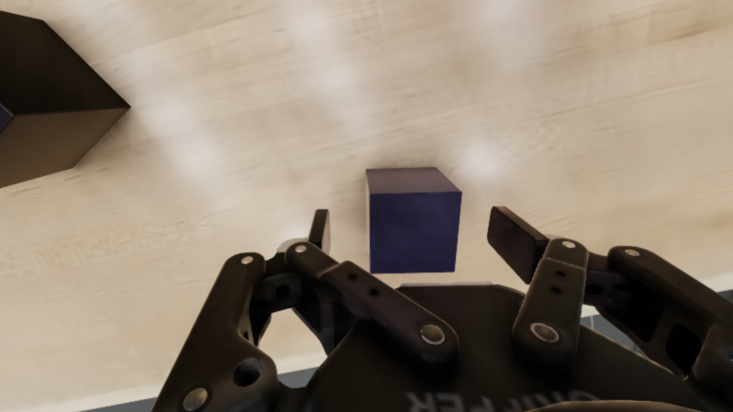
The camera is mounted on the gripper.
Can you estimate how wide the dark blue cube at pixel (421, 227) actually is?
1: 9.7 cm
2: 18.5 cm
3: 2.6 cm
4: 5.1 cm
4
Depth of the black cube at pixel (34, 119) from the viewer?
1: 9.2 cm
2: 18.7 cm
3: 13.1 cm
3
